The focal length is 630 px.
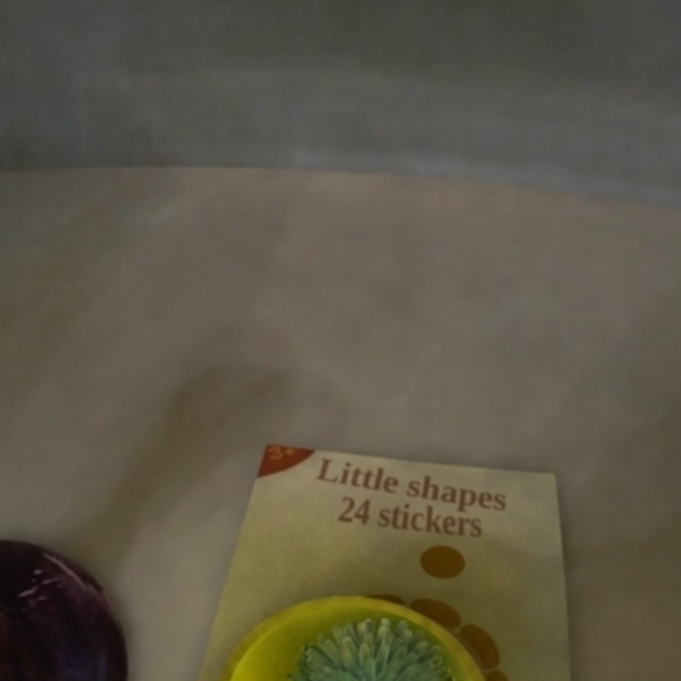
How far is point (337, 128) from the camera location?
1.288ft

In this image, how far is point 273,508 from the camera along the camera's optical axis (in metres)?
0.200

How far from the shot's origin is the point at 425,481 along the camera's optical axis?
0.210 metres

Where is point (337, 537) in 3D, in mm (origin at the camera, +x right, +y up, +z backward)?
(-1, -62, -192)

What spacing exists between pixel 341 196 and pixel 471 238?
8.6 cm

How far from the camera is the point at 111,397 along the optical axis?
0.241 metres

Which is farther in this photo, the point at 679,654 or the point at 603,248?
the point at 603,248

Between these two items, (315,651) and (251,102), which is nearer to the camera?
(315,651)

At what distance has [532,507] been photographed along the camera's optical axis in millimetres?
201

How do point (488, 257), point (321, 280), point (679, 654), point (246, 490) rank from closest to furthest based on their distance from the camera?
1. point (679, 654)
2. point (246, 490)
3. point (321, 280)
4. point (488, 257)

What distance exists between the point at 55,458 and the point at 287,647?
12.3cm

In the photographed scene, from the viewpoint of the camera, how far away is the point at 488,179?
0.404m

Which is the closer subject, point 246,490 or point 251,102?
point 246,490

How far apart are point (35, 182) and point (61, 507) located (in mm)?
297

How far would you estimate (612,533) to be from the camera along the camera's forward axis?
0.195 metres

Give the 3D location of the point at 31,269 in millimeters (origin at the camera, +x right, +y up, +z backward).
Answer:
(-168, 40, -316)

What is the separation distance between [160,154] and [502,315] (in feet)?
0.863

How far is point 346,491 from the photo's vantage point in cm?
20.6

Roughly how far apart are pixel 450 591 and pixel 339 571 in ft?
0.112

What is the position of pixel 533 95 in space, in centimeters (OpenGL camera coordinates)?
(12.1, 15.4, -36.4)

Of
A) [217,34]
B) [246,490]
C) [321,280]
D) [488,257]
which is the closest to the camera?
[246,490]

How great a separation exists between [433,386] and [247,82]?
24.2 cm

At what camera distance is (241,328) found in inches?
10.92
